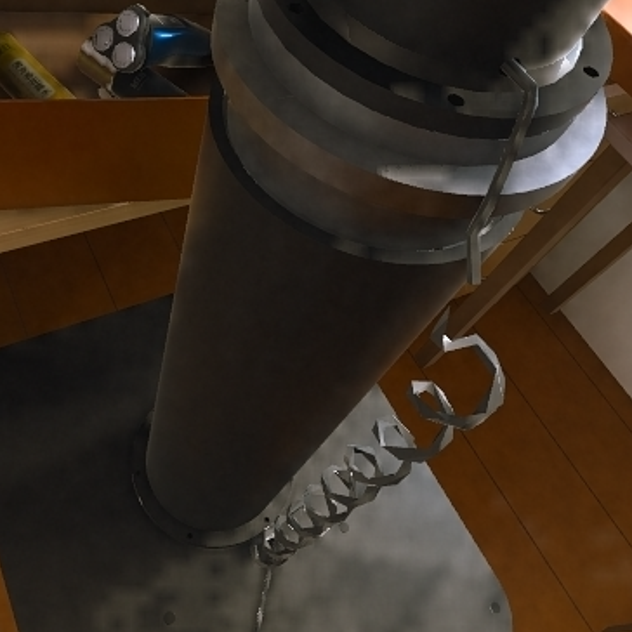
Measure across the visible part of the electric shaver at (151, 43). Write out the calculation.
Actual size ≈ 4.6 cm
Edge pixels: (150, 12), (153, 65)
Size in the image = √((153 - 150)² + (65 - 12)²) = 53 px
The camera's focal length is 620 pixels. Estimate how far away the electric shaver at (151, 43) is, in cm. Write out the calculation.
Depth = focal length × actual size / size in the image = 620 × 4.6 / 53 = 53.8 cm
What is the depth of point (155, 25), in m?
0.541
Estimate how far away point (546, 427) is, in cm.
135.7
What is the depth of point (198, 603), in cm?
69.8
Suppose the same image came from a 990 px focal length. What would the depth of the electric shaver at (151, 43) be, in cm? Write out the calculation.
Depth = focal length × actual size / size in the image = 990 × 4.6 / 53 = 85.9 cm
